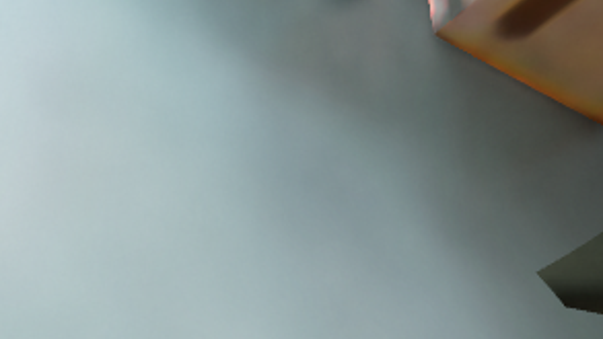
- Estimate depth: the spot at (369, 179). Round it.
- It's 1.8m away.
- From the camera's point of view, is the spot at (365, 321) or the spot at (470, 179) farther away?
- The spot at (470, 179), it's more distant.
- Which of the two, the spot at (466, 309) or the spot at (93, 167), is further from the camera?
- The spot at (466, 309) lies farther out.
